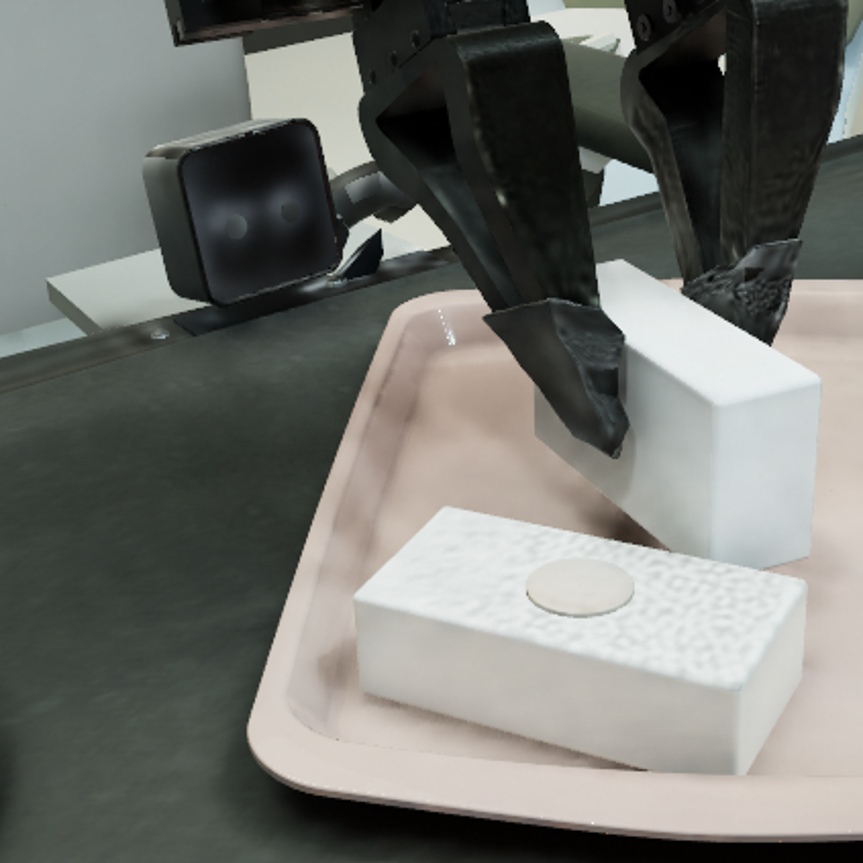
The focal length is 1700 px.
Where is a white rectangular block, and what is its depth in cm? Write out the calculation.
Position in the image: (468, 606)
Edges: (353, 598), (795, 689)
Size in the image = sqrt((795 - 353)**2 + (689 - 598)**2) = 451 px
Physical size ~ 7.8 cm
Depth = focal length * physical size / size in the image = 1700 * 7.8 / 451 = 29.4 cm
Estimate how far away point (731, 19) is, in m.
0.312
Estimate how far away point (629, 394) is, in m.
0.319
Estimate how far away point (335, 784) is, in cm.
27.6
